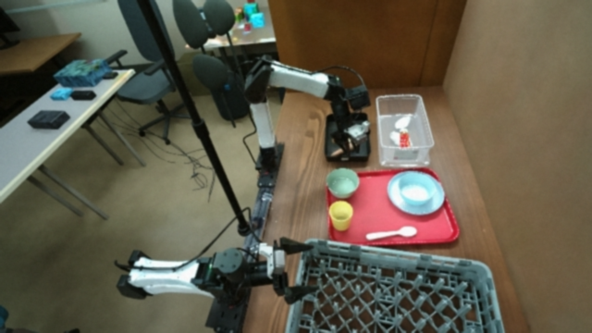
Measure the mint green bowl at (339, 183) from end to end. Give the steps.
Real span: about 11.8 cm
Edge pixels: (326, 183), (358, 183)
Span in pixels = 358 - 326 = 32 px
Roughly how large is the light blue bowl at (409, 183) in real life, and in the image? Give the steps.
Real span: about 12.3 cm
Edge pixels: (403, 175), (428, 200)
Span in pixels = sqrt((428 - 403)^2 + (200 - 175)^2) = 35 px
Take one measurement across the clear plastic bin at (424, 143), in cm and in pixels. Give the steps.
Real span: about 20.5 cm
Edge pixels: (379, 131), (429, 126)
Span in pixels = sqrt((429 - 379)^2 + (131 - 126)^2) = 50 px
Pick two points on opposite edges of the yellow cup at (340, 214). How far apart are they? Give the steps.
Real span: about 9.5 cm
Edge pixels: (340, 201), (340, 230)
Span in pixels = 230 - 201 = 29 px
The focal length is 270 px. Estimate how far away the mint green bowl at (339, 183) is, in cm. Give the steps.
Depth = focal length * real span / span in pixels = 270 * 11.8 / 32 = 99.6 cm
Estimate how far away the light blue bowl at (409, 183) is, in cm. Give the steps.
Depth = focal length * real span / span in pixels = 270 * 12.3 / 35 = 94.9 cm
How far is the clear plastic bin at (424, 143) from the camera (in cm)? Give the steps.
Depth = focal length * real span / span in pixels = 270 * 20.5 / 50 = 110.7 cm
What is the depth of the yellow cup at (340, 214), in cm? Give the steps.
Depth = focal length * real span / span in pixels = 270 * 9.5 / 29 = 88.4 cm
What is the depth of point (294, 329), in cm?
71.2
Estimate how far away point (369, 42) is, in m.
1.257
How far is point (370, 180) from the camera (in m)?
1.052
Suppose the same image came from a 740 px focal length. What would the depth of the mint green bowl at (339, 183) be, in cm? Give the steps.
Depth = focal length * real span / span in pixels = 740 * 11.8 / 32 = 272.9 cm
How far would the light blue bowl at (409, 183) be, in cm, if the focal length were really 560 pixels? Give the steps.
Depth = focal length * real span / span in pixels = 560 * 12.3 / 35 = 196.8 cm
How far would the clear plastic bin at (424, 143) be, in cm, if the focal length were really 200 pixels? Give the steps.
Depth = focal length * real span / span in pixels = 200 * 20.5 / 50 = 82.0 cm
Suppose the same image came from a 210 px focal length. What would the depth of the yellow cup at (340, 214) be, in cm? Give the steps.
Depth = focal length * real span / span in pixels = 210 * 9.5 / 29 = 68.8 cm
